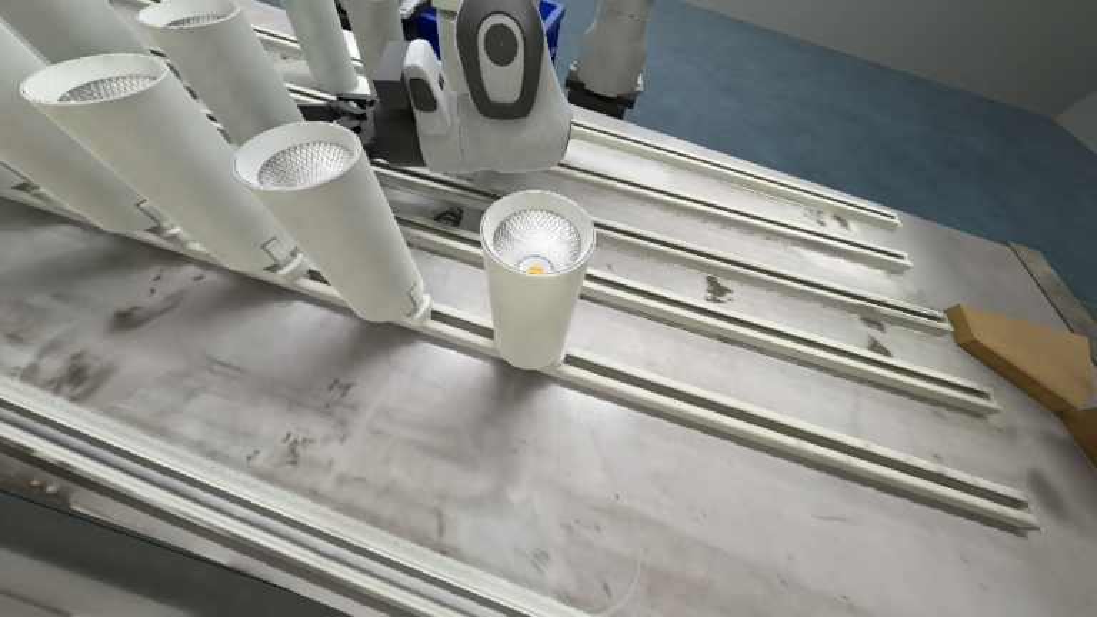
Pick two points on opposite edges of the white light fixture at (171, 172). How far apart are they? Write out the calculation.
Actual size ≈ 8.1 cm
Endpoints: (148, 201), (213, 124)
Size in pixels = sqrt((213 - 148)^2 + (201 - 124)^2) = 101 px
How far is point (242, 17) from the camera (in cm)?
28.9
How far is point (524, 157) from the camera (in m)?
0.386
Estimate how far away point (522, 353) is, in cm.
29.3
